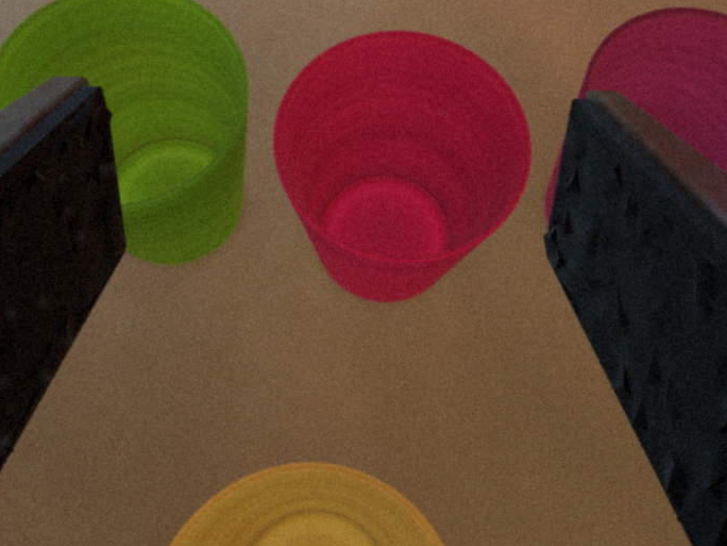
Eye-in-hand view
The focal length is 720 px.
Query: Please determine how far apart the pink plastic cup at (x=406, y=180) and point (x=573, y=406) are. Give it in centimeters. Digits only.
Result: 10.9
Query: I want to know how far point (x=449, y=287) is from the camera. Give it in centimeters. Digits only.
Result: 28.3
Query: nearer the camera? the pink plastic cup at (x=406, y=180) or point (x=24, y=158)
Result: point (x=24, y=158)
Query: Distance between point (x=449, y=287) and point (x=24, y=158) please
Give it in centimeters. Digits only.
Result: 22.7
Query: Let me know the depth of point (x=594, y=42). Give it in centimeters. Digits only.
Result: 32.2
Query: Can you tell how far point (x=139, y=259) is from the camera? Give it in centimeters. Digits only.
Result: 28.2
Query: How far off is point (x=227, y=284) from whoever took this picture? Give it in centimeters. Digits only.
Result: 28.0
Query: Is it point (x=259, y=58) or point (x=573, y=406) that's closer to the camera?
Result: point (x=573, y=406)
